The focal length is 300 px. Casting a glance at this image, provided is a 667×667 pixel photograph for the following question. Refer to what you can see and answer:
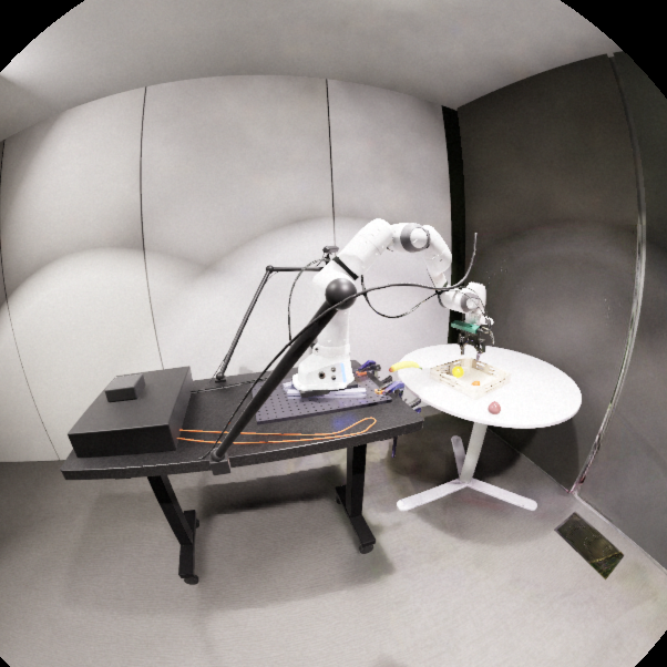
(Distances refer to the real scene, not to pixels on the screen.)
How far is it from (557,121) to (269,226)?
6.402 ft

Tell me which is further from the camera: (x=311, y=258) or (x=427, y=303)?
(x=427, y=303)

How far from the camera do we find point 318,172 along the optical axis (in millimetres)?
1777

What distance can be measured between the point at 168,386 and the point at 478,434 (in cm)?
152.2

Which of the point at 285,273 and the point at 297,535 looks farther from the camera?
the point at 285,273

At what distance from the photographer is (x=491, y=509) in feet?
4.40

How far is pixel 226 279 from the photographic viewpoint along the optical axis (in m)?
1.77

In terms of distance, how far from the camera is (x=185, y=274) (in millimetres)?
1678

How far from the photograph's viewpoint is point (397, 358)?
7.576 ft

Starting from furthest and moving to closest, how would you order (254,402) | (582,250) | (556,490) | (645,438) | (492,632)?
(556,490)
(582,250)
(645,438)
(492,632)
(254,402)

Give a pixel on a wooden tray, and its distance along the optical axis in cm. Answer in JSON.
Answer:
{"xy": [451, 381], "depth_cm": 124.0}

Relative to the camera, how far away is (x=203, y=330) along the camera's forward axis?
70.74 inches

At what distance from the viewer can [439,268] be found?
108.8cm

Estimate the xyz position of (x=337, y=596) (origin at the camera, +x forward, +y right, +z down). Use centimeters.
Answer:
(92.4, 2.9, 111.1)

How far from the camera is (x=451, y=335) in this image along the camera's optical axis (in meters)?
2.44

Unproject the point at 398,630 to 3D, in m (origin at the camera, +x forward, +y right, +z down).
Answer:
(0.739, 0.277, 1.156)

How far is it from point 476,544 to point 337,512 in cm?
78.3

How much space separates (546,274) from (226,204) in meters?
2.01
